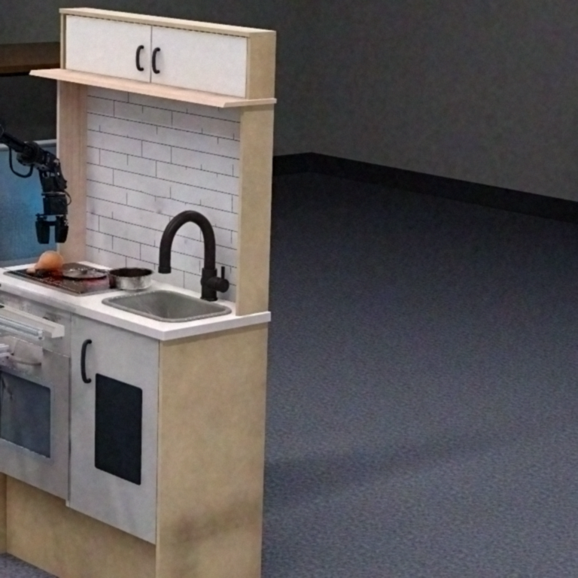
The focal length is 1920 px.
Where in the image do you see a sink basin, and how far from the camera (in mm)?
[165, 304], 4006 mm

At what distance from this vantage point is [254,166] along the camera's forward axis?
12.403 feet

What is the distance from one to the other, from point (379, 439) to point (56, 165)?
4.922 ft

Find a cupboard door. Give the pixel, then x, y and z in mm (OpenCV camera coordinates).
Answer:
(114, 52), at (-368, -498, 4034)

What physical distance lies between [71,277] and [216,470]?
1.827ft

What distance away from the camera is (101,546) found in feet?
13.201

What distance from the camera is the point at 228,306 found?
153.75 inches

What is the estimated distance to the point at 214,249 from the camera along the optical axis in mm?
3933

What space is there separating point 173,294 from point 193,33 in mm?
547

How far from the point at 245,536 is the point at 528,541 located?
0.837 m

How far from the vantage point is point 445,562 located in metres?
4.318

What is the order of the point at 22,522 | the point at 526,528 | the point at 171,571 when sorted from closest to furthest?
the point at 171,571
the point at 22,522
the point at 526,528

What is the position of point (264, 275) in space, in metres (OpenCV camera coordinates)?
(-0.049, -0.026, 3.852)

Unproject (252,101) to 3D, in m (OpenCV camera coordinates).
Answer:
(-0.071, -0.364, 3.731)

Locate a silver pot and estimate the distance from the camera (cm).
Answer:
(136, 276), 408.9 cm

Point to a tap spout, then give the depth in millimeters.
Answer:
(207,230), 3911 millimeters

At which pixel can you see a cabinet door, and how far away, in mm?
(117, 423), 3834 mm

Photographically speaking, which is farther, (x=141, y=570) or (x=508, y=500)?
(x=508, y=500)

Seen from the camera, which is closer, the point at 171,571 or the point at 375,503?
the point at 171,571

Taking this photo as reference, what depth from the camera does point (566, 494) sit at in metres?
4.816

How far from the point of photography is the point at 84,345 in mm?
3859

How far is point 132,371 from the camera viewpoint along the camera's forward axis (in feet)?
12.408
